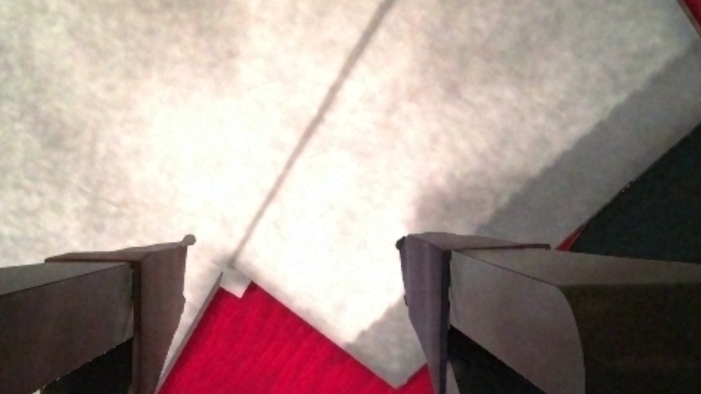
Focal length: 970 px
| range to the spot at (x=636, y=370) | 0.080 m |
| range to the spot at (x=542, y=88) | 0.192 m |
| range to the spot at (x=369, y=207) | 0.205 m |
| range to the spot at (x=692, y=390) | 0.080 m |
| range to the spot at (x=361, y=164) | 0.201 m |
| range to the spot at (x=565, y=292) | 0.085 m |
